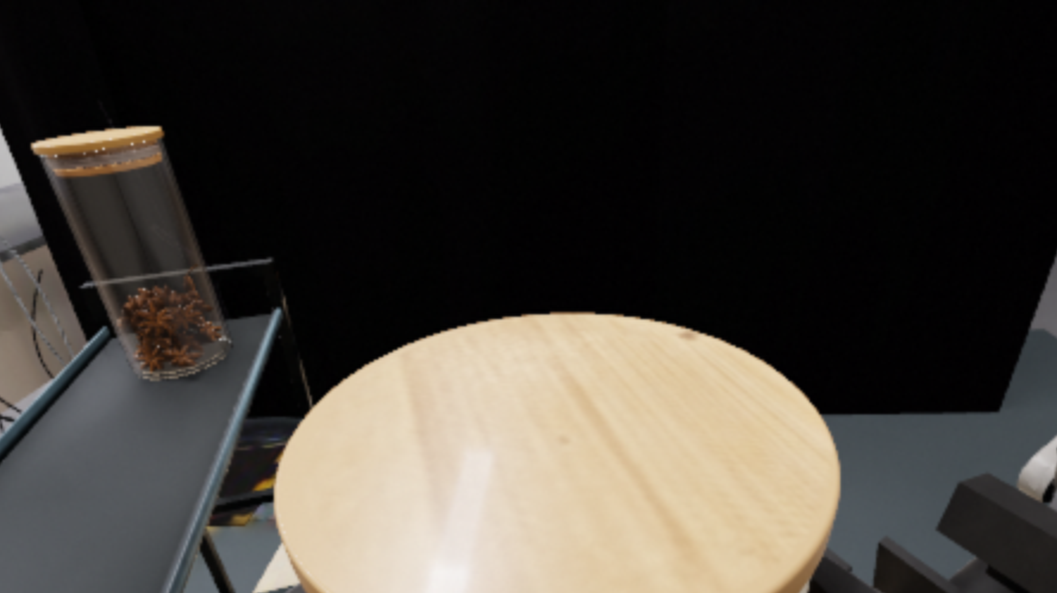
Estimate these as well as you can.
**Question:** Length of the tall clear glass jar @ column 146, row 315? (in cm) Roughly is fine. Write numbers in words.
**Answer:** fifteen centimetres

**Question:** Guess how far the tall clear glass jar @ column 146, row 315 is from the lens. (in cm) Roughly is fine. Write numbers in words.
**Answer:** forty centimetres

